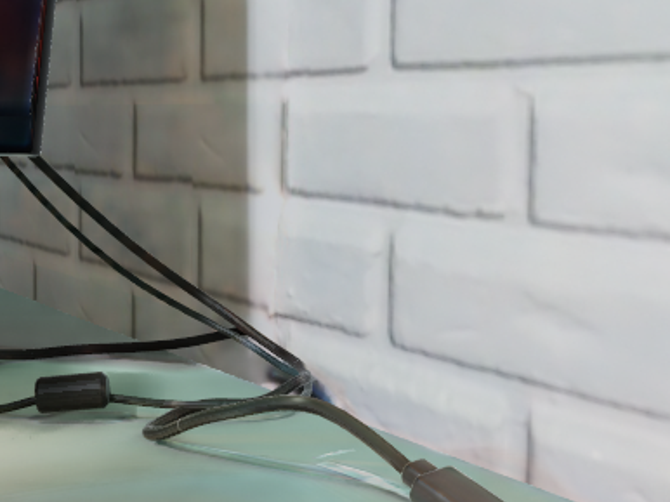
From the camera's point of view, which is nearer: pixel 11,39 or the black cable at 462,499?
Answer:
Should be the black cable at 462,499.
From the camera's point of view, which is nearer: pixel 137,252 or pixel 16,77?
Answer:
Should be pixel 16,77.
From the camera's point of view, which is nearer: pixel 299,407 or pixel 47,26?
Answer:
Should be pixel 299,407.
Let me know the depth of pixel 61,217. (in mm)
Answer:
Estimated at 626 mm.
